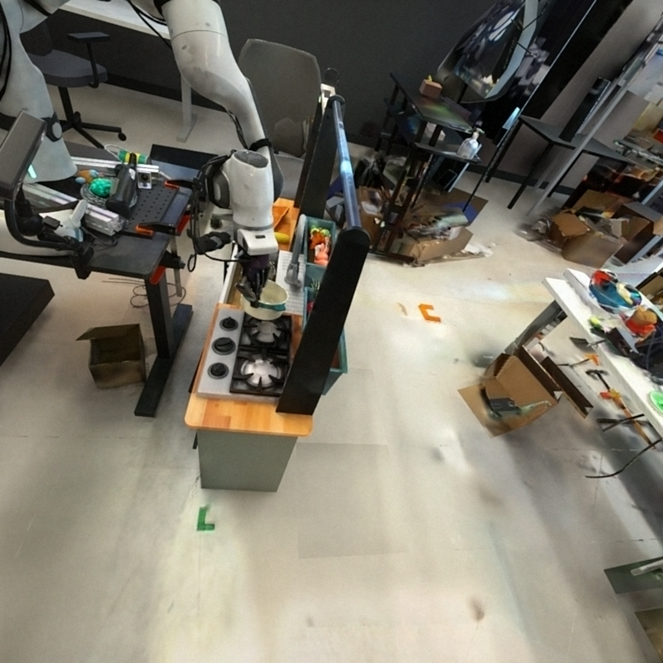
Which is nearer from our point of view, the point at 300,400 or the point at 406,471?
the point at 300,400

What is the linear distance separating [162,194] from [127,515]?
3.326ft

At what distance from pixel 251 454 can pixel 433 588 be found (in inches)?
31.05

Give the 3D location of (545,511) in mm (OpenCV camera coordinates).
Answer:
(907, 765, 1459)

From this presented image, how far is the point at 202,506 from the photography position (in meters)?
1.16

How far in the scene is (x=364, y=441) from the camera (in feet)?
4.83

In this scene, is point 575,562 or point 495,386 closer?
point 575,562

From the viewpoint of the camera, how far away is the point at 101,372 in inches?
50.64

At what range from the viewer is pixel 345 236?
19.04 inches

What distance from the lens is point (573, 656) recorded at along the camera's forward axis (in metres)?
1.13

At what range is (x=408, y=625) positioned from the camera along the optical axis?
1080 mm

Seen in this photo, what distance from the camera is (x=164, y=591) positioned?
3.263ft

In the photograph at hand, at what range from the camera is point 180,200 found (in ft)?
3.54

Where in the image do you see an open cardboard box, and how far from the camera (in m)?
(110,364), 1.273 m

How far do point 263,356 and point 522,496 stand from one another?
132.8 centimetres

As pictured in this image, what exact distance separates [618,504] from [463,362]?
3.018ft

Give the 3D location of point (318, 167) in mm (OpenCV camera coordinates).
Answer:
(-39, -509, 1067)

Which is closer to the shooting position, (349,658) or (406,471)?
(349,658)
